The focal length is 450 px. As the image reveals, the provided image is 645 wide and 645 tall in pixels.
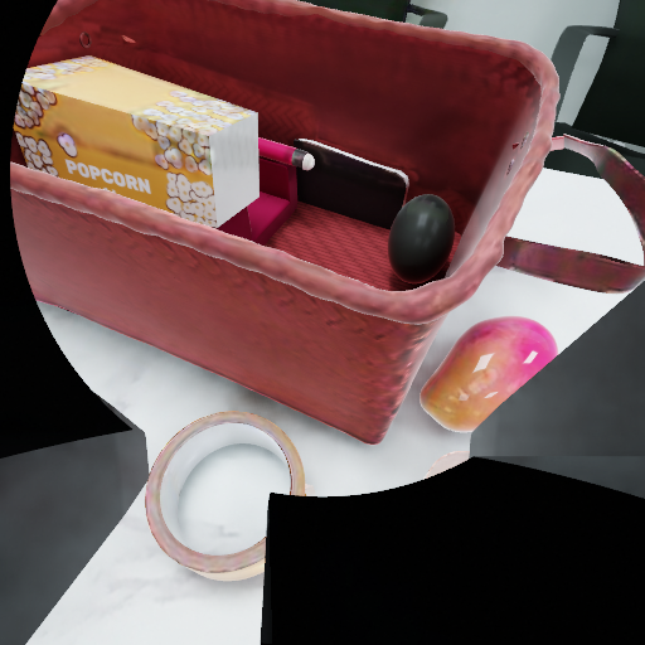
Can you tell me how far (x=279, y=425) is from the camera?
13.15 inches

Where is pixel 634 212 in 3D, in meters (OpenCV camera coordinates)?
(0.179, -0.063, 0.260)

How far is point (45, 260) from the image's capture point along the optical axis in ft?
1.022

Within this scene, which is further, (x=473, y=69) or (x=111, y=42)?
(x=111, y=42)

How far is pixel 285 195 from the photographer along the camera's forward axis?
0.436 m

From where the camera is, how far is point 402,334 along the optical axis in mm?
207

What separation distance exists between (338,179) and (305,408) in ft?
0.729

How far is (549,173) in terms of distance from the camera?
1.657 feet

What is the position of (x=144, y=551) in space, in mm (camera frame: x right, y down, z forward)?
(-112, 144, 286)

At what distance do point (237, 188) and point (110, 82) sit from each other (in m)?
0.123

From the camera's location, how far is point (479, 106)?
0.355 metres

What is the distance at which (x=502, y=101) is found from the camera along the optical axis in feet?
1.130

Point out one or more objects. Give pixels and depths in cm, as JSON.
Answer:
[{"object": "dark ovoid", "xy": [431, 216], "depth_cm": 34.9}, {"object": "tape roll", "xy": [251, 559], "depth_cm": 24.7}, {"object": "magenta rod", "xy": [292, 156], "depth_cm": 39.7}]

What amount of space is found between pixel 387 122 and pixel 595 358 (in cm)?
37.9

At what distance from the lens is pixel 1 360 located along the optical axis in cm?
1.6

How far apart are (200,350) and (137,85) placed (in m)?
0.207

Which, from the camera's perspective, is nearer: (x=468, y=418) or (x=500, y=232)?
(x=500, y=232)

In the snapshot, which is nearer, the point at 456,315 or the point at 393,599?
the point at 393,599
